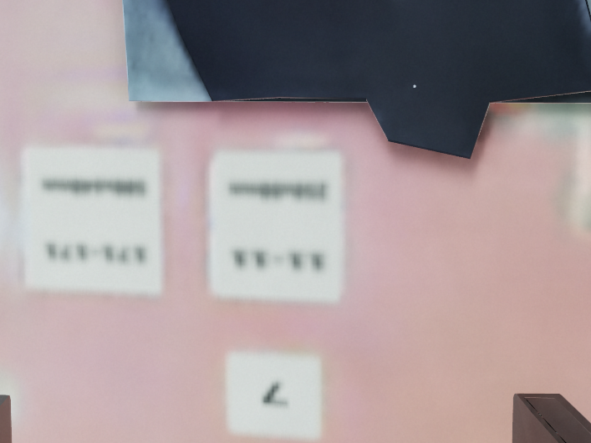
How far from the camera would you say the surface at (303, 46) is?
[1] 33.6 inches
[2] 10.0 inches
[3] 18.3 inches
2
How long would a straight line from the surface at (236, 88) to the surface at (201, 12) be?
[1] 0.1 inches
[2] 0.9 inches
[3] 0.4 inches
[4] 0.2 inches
2
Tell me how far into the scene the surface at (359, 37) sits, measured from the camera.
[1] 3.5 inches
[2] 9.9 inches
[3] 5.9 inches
2
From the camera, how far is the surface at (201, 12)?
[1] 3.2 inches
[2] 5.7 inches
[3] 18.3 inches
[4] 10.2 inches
4
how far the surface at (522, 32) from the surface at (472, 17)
0.5 inches.
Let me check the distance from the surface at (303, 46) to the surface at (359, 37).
0.6 inches.
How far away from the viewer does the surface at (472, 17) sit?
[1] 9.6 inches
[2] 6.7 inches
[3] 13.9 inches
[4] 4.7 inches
1
